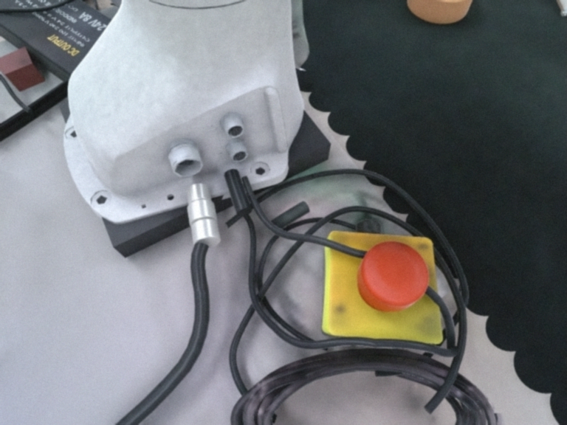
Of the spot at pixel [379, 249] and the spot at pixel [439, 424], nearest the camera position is the spot at pixel [379, 249].
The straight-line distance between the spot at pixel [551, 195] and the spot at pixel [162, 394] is 38 centimetres.
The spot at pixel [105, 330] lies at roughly 28 centimetres from the camera.
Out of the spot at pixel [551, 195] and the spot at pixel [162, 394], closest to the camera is the spot at pixel [162, 394].
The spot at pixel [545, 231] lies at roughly 33 centimetres from the camera.
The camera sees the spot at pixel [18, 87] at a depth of 39 centimetres.
